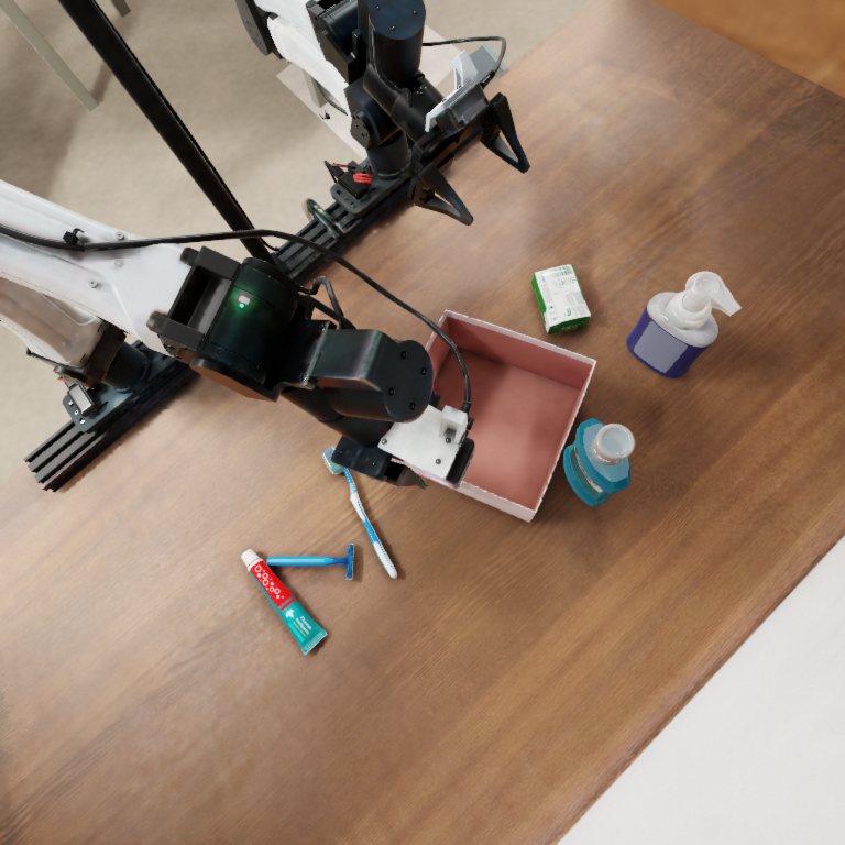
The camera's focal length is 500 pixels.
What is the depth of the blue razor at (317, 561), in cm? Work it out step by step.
Physical size ~ 11.2 cm
Edge pixels: (266, 561), (353, 561)
Size in pixels = 353 - 266 = 87 px
Distance from the camera = focal length * physical size / size in pixels = 500 * 11.2 / 87 = 64.4 cm
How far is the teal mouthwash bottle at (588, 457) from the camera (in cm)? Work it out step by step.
Physical size ~ 6.7 cm
Edge pixels: (575, 438), (614, 493)
Size in pixels = sqrt((614 - 575)**2 + (493 - 438)**2) = 67 px
Distance from the camera = focal length * physical size / size in pixels = 500 * 6.7 / 67 = 50.0 cm
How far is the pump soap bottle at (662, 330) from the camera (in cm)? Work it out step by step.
Physical size ~ 7.8 cm
Edge pixels: (641, 316), (700, 354)
Size in pixels = sqrt((700 - 641)**2 + (354 - 316)**2) = 70 px
Distance from the camera = focal length * physical size / size in pixels = 500 * 7.8 / 70 = 55.7 cm
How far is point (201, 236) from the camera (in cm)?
32.4
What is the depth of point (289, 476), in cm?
66.9
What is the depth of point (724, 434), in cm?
61.3
